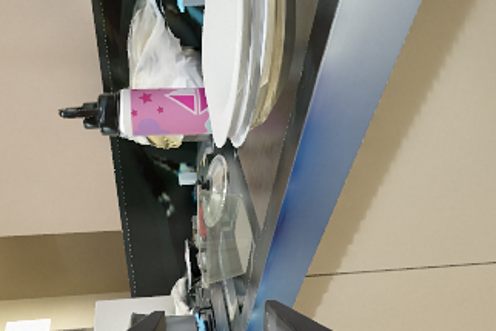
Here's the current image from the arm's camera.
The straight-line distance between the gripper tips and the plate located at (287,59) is 36cm.
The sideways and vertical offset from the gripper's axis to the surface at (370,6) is 12cm to the right and 10cm up.
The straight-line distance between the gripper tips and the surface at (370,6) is 28cm.
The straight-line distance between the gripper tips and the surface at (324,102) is 29cm.
